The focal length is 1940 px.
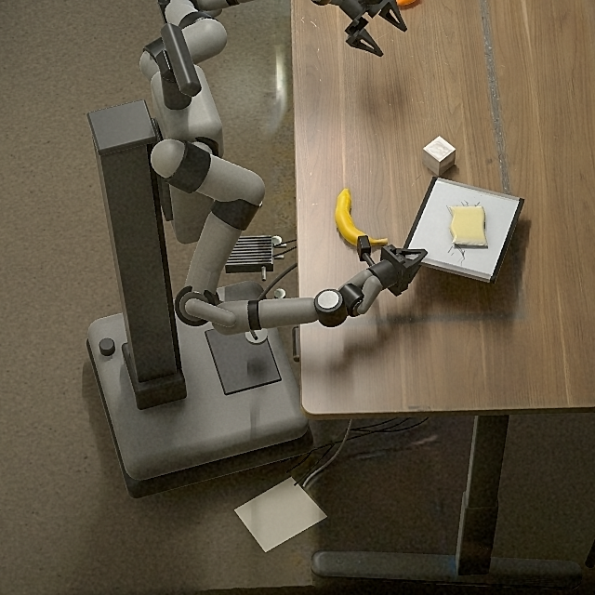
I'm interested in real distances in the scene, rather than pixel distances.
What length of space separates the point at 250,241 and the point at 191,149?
1.022 metres

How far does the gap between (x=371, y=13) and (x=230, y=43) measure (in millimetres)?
1459

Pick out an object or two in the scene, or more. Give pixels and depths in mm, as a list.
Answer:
- yellow toy banana (345, 204): 4331 mm
- small whiteboard (487, 259): 4166 mm
- block (438, 151): 4378 mm

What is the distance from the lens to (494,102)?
14.835 ft

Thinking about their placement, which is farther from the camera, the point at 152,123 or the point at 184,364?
the point at 184,364

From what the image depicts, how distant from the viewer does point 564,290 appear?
4.231 m

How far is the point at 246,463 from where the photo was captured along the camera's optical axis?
16.066 ft

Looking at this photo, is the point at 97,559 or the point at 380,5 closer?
the point at 380,5

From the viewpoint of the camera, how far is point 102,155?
4.039 m

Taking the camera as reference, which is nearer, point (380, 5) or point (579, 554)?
point (380, 5)

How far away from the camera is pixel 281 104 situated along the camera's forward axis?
564.2 centimetres

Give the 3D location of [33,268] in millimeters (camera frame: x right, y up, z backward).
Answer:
(-728, 81, -5341)

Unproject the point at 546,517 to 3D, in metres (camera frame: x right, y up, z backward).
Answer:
(0.627, -0.554, -4.894)

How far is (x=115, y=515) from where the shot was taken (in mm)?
4919

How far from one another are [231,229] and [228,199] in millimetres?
65

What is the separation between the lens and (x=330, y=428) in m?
5.047

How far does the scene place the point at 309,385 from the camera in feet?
13.485

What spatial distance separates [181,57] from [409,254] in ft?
2.171
